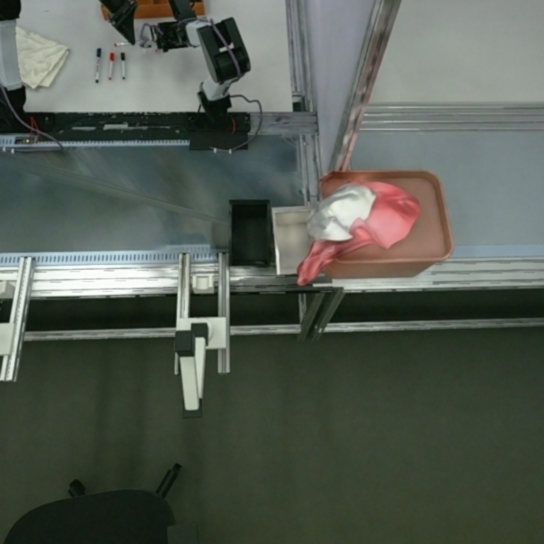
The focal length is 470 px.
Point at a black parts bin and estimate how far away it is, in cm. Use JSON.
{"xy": [251, 214], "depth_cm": 135.1}
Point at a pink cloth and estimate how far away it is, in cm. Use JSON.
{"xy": [392, 219], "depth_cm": 116.0}
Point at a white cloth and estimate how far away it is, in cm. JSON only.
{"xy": [347, 197], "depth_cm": 116.8}
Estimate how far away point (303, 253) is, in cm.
133.8
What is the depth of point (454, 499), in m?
1.825
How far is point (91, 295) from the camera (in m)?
1.275
